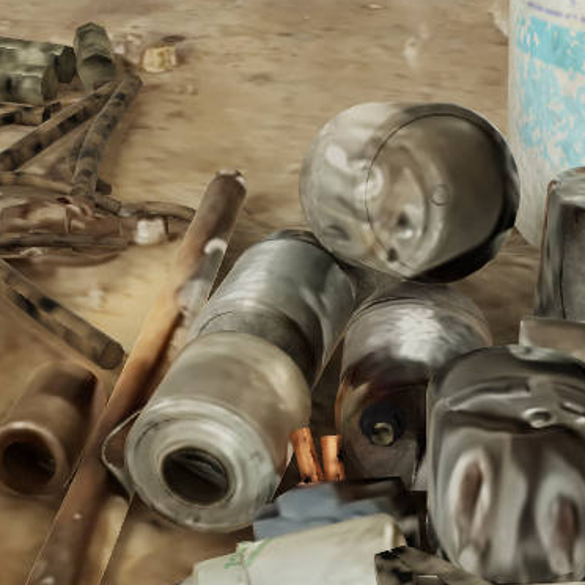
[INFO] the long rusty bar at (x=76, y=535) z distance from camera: 43.8 centimeters
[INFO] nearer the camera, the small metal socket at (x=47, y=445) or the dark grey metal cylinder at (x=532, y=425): The dark grey metal cylinder
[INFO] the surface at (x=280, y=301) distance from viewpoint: 51.4 centimeters
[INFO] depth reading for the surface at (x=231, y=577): 37.0 centimeters
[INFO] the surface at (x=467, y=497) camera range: 40.3 centimeters
